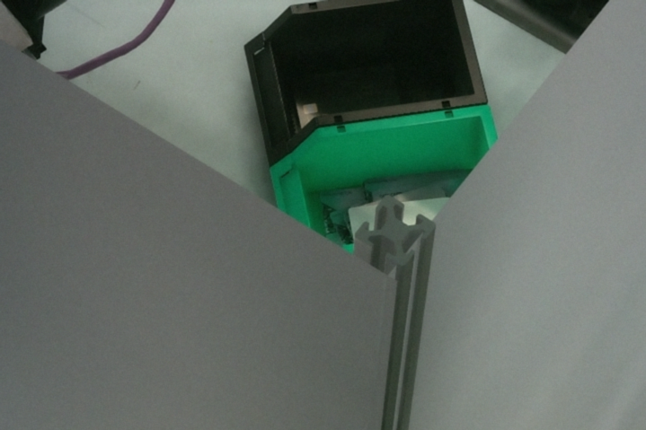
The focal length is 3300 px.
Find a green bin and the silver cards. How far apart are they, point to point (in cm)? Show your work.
Green bin: at (329, 166), depth ~ 268.6 cm
Silver cards: at (346, 198), depth ~ 270.8 cm
Gap across the image ~ 2.9 cm
Depth gap = 270.8 - 268.6 = 2.2 cm
Distance = sqrt(gap across the image**2 + depth gap**2) = sqrt(2.9**2 + 2.2**2) = 3.6 cm
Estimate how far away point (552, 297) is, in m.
1.97
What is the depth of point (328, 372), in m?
1.73
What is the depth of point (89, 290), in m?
1.83
